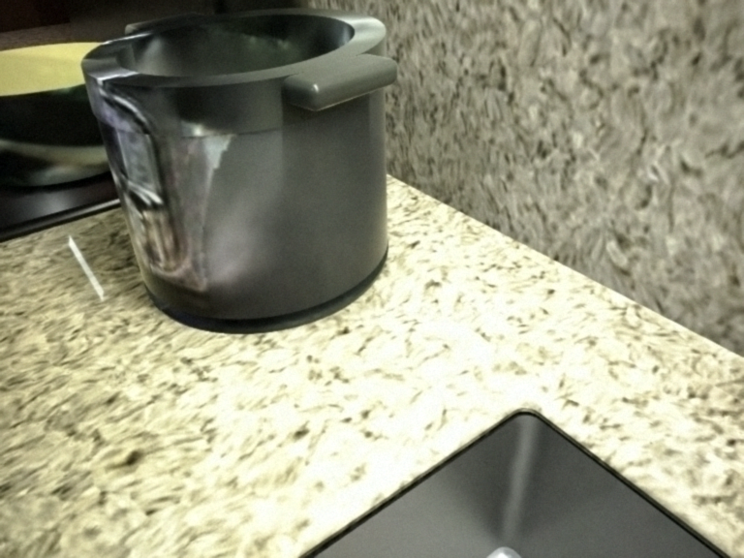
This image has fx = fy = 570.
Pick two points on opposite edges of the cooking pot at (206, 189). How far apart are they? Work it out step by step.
True size: about 18.2 cm
Edges: (118, 195), (385, 141)
Size in the image = sqrt((385 - 118)^2 + (195 - 141)^2) = 272 px
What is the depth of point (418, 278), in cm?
45.1
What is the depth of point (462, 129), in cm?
49.5
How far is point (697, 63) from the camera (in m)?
0.322
